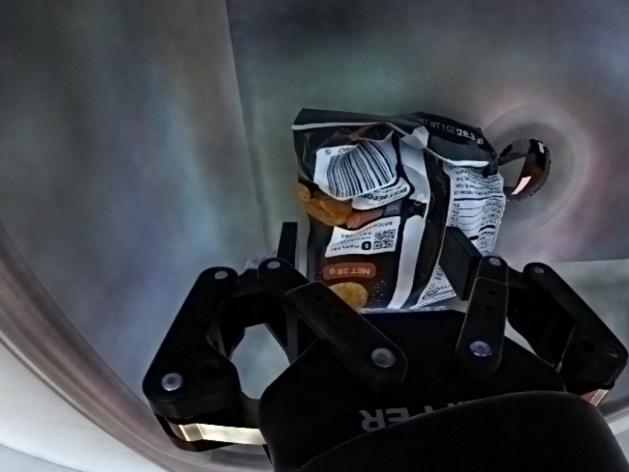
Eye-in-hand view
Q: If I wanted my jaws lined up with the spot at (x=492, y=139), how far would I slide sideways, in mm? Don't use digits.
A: Sixty-eight millimetres to the right.
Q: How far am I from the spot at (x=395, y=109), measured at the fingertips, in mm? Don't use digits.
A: Sixty-two millimetres.
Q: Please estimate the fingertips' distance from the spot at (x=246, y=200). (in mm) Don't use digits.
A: Sixty-six millimetres.
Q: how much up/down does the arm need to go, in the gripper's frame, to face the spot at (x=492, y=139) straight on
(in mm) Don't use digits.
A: Fifty-one millimetres up.
